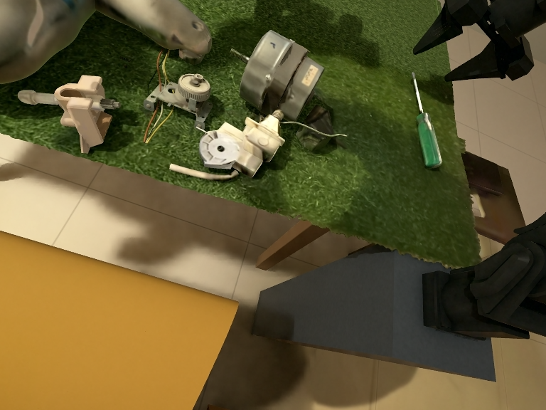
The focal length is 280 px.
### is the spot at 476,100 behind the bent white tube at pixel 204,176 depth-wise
yep

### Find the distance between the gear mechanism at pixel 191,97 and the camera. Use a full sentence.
The camera is separated from the gear mechanism at pixel 191,97 by 31.8 cm.

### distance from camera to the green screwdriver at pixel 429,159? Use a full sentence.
The camera is separated from the green screwdriver at pixel 429,159 by 41.3 cm.

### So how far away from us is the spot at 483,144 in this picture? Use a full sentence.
The scene depth at the spot at 483,144 is 168.5 cm.

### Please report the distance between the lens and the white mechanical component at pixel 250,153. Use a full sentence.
Measured from the camera, the white mechanical component at pixel 250,153 is 32.8 cm away.

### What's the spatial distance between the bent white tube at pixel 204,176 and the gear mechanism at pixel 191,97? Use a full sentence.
In the real scene, the bent white tube at pixel 204,176 and the gear mechanism at pixel 191,97 are separated by 9.0 cm, point to point.

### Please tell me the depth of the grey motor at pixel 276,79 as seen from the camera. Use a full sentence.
The camera's distance to the grey motor at pixel 276,79 comes out to 30.9 cm.

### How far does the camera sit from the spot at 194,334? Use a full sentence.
Seen from the camera, the spot at 194,334 lies at a depth of 30.3 cm.

